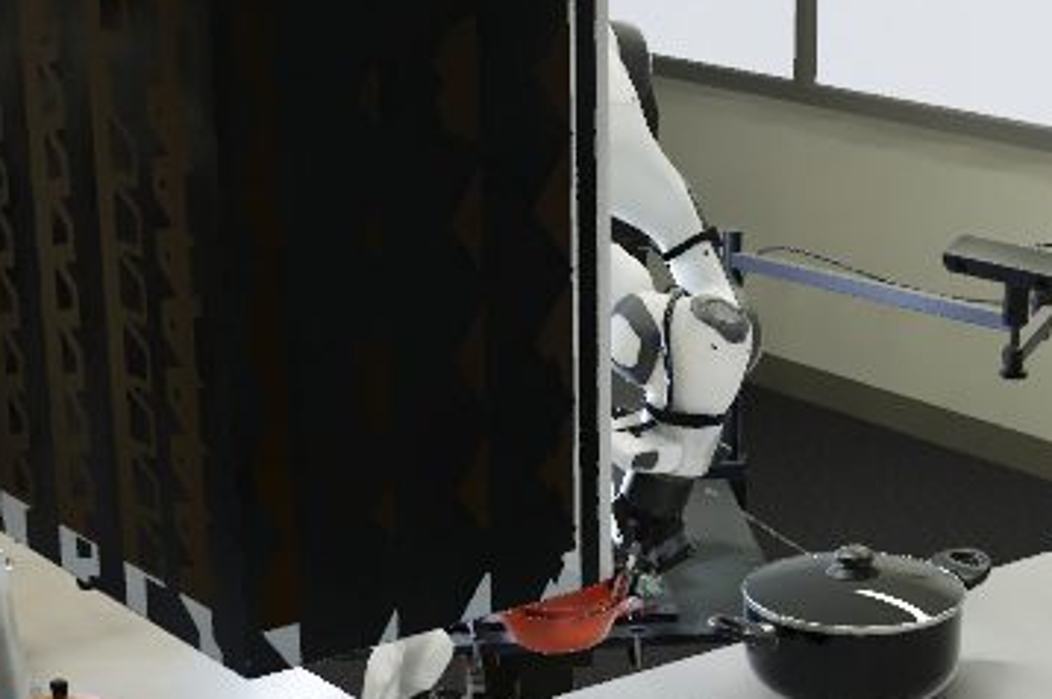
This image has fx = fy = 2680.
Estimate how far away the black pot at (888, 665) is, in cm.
294.4
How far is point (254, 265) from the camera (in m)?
1.741
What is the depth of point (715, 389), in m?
2.793
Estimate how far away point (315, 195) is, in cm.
175.1
